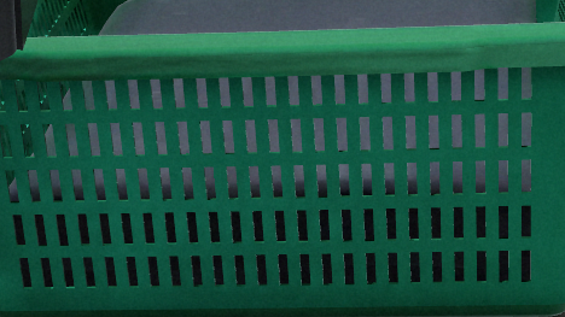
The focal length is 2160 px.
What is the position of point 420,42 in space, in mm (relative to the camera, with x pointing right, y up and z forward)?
(41, 34, 636)

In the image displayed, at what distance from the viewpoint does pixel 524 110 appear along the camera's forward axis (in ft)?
2.174

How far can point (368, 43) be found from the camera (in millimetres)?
637

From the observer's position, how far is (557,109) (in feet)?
2.172

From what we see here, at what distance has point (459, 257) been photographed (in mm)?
704

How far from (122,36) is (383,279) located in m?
0.120

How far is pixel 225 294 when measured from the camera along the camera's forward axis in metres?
0.706

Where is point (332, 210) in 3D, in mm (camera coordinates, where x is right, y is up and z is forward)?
(16, -17, 686)

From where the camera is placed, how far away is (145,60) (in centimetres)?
64.1

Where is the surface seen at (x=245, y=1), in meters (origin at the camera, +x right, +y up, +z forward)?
(-0.016, 0.067, 0.924)

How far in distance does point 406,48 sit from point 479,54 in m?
0.022

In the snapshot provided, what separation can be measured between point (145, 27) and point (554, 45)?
0.292 m

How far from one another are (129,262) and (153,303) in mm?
16

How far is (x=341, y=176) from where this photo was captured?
70.4 cm

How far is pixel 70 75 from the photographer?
64.4 cm

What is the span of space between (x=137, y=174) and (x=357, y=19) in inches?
8.94

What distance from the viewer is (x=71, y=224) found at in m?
0.696
